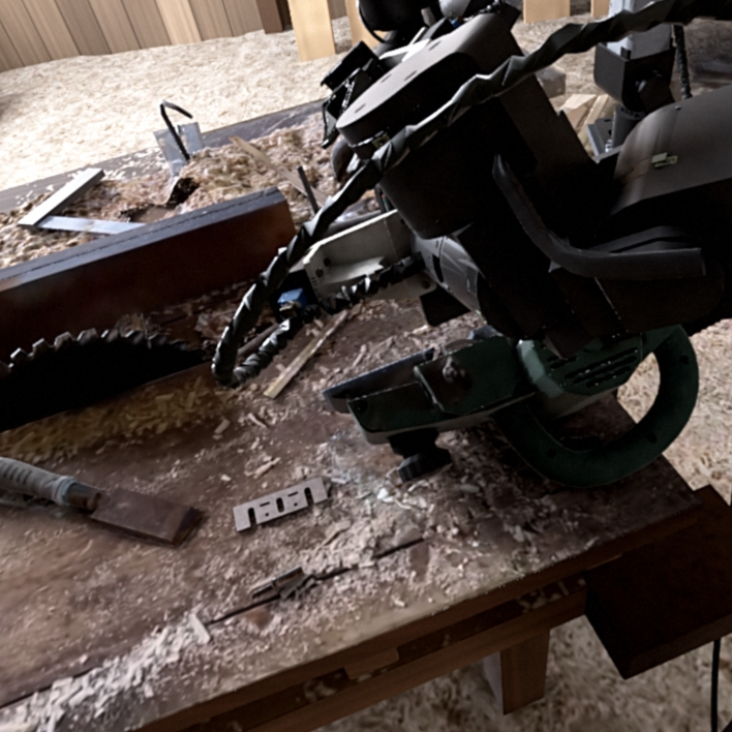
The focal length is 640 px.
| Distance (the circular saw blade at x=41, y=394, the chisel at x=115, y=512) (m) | 0.18 |
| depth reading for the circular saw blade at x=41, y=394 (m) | 0.68 |
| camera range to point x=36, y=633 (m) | 0.53 |
